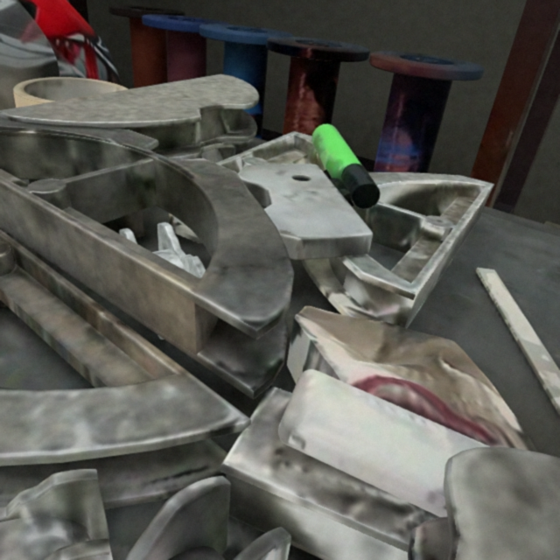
The z-distance from the camera to the spot at <93, 59> is 0.498 metres.
From the viewpoint of this photo, the white rectangular bar at <385, 430> is 0.127 metres away.
In the depth comparison of the grey half-moon block at <202, 117> and the off-white strip at <512, 310>, the closer one is the off-white strip.
The spot at <155, 98> and the spot at <59, 297> differ in depth, and the closer of them is the spot at <59, 297>.
Of the spot at <493, 296> and the spot at <266, 500>, the one in front from the camera's view is the spot at <266, 500>.
In this image, the depth of the spot at <8, 500> is roughly 0.142 metres.
